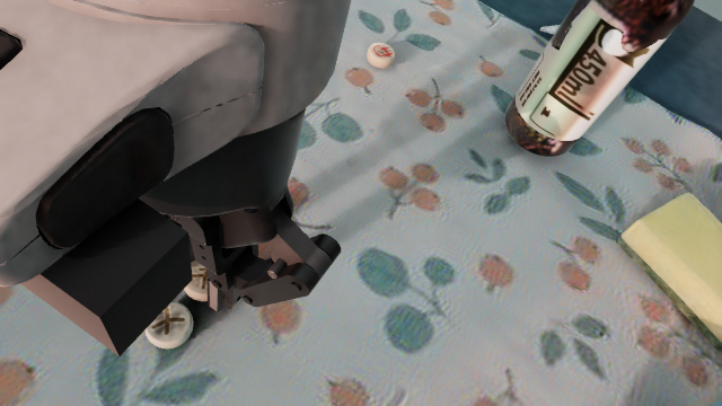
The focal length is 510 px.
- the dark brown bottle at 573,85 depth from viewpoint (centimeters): 36
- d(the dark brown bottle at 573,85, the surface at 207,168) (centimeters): 30
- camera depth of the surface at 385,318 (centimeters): 31
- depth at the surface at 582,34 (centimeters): 34
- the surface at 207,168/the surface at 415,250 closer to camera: surface at 207,168
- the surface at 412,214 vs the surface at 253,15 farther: surface at 412,214
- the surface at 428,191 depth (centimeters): 38
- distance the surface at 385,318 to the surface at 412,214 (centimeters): 8
